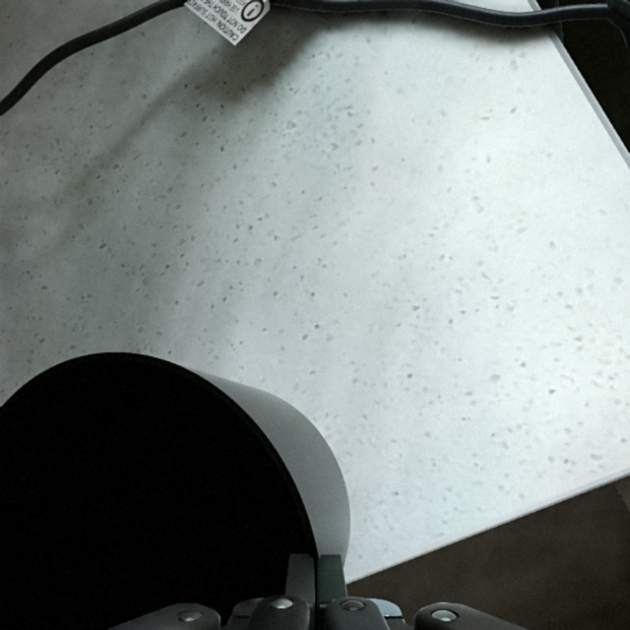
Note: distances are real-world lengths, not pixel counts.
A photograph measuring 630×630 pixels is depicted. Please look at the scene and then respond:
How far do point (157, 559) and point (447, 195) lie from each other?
0.777 ft

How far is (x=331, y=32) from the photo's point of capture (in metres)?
0.36

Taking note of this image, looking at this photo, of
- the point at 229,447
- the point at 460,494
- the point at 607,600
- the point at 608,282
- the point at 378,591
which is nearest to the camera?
the point at 229,447

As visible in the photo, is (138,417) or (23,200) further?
(23,200)

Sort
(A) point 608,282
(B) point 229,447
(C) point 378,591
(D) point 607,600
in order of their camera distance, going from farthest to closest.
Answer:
(C) point 378,591, (D) point 607,600, (A) point 608,282, (B) point 229,447

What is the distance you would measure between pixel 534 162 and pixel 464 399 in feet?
0.43

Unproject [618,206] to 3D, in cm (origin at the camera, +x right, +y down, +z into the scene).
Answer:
(15.5, -5.5, 30.8)

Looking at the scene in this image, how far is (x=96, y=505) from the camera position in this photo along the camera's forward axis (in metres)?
0.26

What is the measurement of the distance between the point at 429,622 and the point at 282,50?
34.3cm

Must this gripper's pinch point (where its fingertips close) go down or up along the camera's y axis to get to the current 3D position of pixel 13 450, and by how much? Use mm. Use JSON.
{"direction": "up", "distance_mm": 29}

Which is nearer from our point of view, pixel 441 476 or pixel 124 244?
pixel 441 476

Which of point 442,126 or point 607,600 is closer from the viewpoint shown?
point 442,126

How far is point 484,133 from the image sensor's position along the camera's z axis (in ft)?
1.09

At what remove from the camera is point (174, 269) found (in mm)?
396

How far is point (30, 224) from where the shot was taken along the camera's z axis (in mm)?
438

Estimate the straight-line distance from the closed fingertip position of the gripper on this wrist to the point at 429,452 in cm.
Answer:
17.7

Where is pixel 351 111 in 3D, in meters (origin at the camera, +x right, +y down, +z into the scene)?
(0.022, -0.120, 0.358)

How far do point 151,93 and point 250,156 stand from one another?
8.9 centimetres

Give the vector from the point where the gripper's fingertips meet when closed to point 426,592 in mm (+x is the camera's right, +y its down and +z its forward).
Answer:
(89, 144, 313)

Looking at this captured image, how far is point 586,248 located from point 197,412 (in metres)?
0.21

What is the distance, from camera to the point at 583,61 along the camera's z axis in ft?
2.21

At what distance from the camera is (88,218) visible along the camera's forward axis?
421 millimetres

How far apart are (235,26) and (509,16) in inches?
6.10

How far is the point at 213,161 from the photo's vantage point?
1.275 ft

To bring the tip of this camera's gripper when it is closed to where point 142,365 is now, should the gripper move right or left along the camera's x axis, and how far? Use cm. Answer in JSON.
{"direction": "left", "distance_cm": 5.7}

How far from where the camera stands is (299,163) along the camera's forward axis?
368 millimetres

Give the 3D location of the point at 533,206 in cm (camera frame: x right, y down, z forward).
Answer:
(11.6, -5.8, 32.2)
